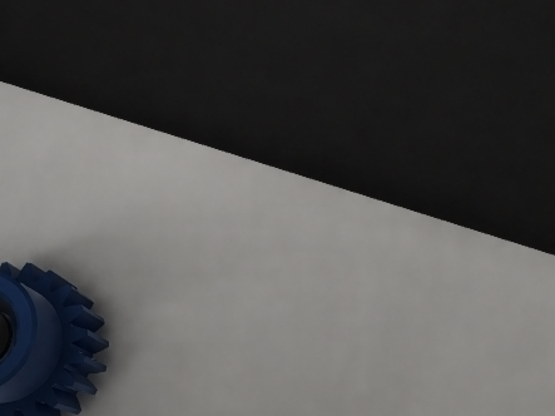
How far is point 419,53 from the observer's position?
17.0 cm

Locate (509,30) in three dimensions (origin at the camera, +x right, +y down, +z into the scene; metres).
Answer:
(0.037, -0.028, 0.169)

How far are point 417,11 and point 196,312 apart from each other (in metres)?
0.060

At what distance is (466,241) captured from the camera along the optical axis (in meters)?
0.154

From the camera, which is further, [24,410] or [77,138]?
[77,138]

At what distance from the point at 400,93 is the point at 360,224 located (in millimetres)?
25

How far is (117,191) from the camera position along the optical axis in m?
0.164

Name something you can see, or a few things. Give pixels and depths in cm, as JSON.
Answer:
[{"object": "small blue gear", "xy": [54, 326], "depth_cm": 14.5}]

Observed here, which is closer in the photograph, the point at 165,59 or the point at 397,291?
the point at 397,291

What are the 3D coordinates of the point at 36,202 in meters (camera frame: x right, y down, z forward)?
(-0.036, -0.001, 0.165)

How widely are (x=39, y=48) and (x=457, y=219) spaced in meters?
0.074

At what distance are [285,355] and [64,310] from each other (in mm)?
31

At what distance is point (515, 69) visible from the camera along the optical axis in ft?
0.547

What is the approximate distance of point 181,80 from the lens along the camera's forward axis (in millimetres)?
174

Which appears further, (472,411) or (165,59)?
(165,59)

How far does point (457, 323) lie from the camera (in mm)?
151

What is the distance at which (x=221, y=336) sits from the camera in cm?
15.6

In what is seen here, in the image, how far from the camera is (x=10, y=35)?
0.593ft
